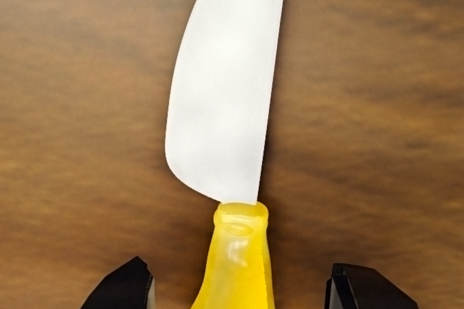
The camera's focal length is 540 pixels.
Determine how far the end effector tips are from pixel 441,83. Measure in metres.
Distance from the fingertips to pixel 441,83: 0.075 m.
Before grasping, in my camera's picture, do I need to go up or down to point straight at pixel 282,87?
To be aimed dead at pixel 282,87, I should move in my camera view up.
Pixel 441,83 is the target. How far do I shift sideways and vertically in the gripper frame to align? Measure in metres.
The in-plane displacement from the gripper axis to pixel 441,83 amounts to 0.052 m to the right and 0.050 m up.
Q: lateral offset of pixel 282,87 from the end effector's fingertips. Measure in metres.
The horizontal offset in the image from the tool tip to pixel 282,87 is 0.012 m to the right.
